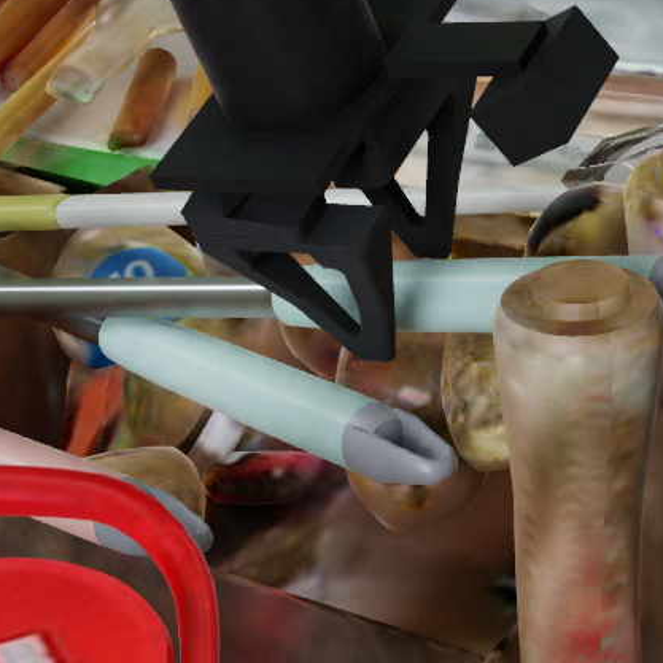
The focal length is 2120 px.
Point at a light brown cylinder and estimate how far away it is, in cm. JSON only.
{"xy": [589, 396], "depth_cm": 64.7}
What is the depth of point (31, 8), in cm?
123.0
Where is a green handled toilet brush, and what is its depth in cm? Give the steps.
Pixel: (212, 377)
Endpoints: (234, 419), (260, 354)
Size in pixels = sqrt((260 - 234)^2 + (419 - 354)^2) = 70 px
Actual size ≈ 2.6 cm
Depth = focal length * actual size / size in pixels = 2120 * 2.6 / 70 = 78.7 cm
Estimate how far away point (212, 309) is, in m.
0.792
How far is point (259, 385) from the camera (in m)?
0.757
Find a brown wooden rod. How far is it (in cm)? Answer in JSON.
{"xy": [139, 120], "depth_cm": 112.5}
